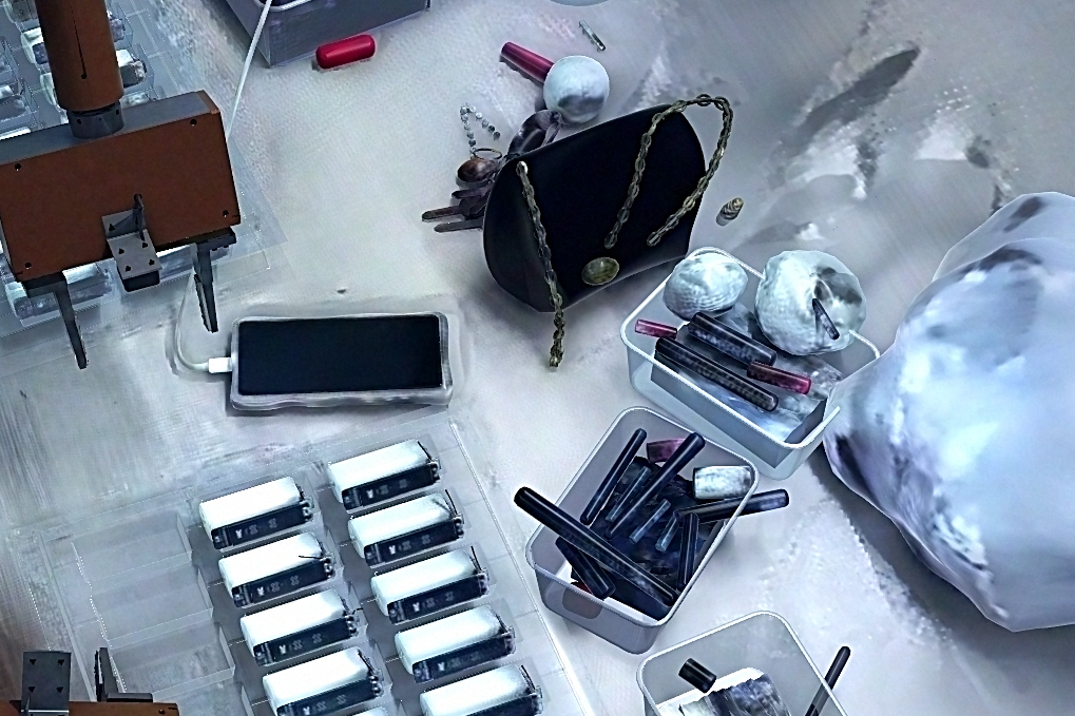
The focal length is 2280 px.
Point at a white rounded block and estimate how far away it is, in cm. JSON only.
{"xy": [250, 504], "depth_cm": 159.3}
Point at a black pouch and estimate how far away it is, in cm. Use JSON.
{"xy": [551, 254], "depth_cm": 163.4}
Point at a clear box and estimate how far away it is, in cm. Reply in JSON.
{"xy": [793, 674], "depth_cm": 153.1}
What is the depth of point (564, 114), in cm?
182.5
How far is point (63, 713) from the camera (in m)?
1.317
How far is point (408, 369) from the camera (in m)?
1.677
